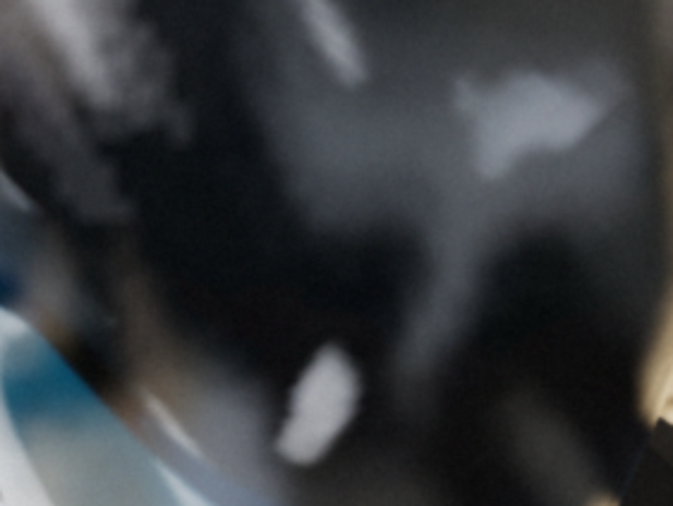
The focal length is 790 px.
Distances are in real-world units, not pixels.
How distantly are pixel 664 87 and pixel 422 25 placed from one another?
18 mm

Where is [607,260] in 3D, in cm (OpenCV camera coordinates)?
(1.8, 0.0, 5.7)

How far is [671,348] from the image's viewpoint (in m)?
0.070

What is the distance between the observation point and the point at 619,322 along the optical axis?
0.202ft

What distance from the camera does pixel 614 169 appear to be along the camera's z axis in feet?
0.173

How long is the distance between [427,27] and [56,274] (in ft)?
0.094

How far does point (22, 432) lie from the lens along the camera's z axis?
0.071 metres

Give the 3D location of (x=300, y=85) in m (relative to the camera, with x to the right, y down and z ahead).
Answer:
(-0.002, -0.009, 0.042)

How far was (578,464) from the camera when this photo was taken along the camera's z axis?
7.1 centimetres

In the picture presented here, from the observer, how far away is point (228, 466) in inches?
2.36

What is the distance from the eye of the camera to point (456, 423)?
2.36 inches

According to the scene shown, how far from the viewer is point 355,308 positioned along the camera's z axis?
0.051 metres

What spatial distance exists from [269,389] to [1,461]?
4.3cm

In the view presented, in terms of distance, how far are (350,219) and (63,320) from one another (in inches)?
0.87

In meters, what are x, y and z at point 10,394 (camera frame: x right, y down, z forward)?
(-0.028, 0.012, 0.067)

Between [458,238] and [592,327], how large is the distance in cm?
1.6

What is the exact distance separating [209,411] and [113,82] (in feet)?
0.082

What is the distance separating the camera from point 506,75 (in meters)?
0.046
